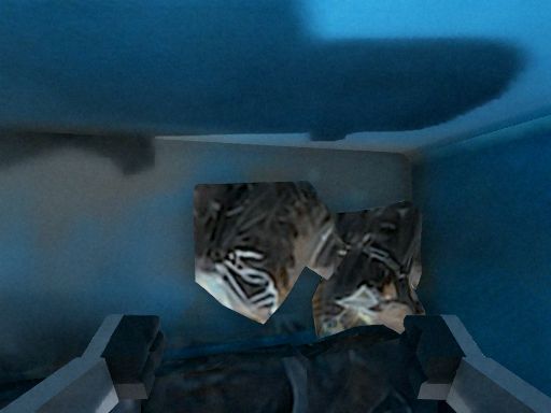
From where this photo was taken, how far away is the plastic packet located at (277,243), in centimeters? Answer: Somewhere near 15.0 centimeters.
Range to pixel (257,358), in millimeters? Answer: Roughly 156 millimeters.
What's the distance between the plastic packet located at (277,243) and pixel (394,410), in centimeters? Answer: Just about 10.7 centimeters.
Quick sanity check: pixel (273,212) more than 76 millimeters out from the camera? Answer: Yes.
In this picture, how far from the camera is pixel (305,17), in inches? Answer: It's 2.7 inches away.
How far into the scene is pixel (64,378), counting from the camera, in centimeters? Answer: It's 8.0 centimeters away.
